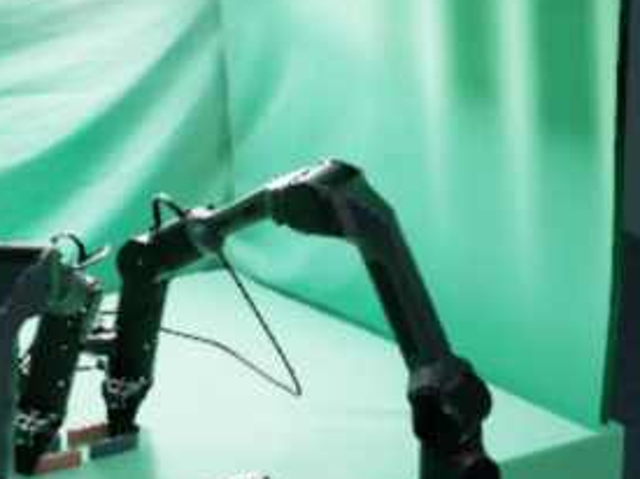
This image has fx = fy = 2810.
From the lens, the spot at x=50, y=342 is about 3.19m away.
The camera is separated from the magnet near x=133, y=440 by 3.35m.
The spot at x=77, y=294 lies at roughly 3.12m from the camera.
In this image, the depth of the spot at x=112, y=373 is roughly 3.33m.
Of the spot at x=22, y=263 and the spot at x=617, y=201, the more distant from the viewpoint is the spot at x=617, y=201.
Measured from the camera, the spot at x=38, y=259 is 2.91m away.
